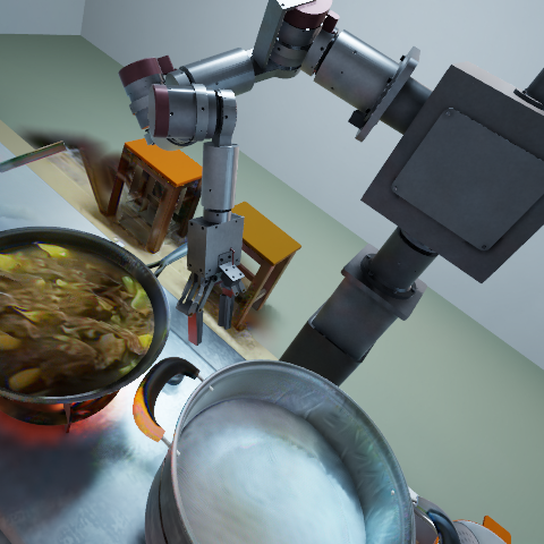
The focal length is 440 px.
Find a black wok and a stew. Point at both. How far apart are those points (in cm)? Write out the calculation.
Black wok: pixel (44, 236), depth: about 77.2 cm
Stew: pixel (112, 312), depth: about 71.3 cm
Offset across the image: about 18.4 cm
Depth offset = 77.2 - 71.3 = 5.9 cm
Total distance = sqrt(offset across the image^2 + depth offset^2) = sqrt(18.4^2 + 5.9^2) = 19.3 cm
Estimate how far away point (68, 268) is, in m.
0.750
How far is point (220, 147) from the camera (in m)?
0.600
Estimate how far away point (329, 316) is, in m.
1.051
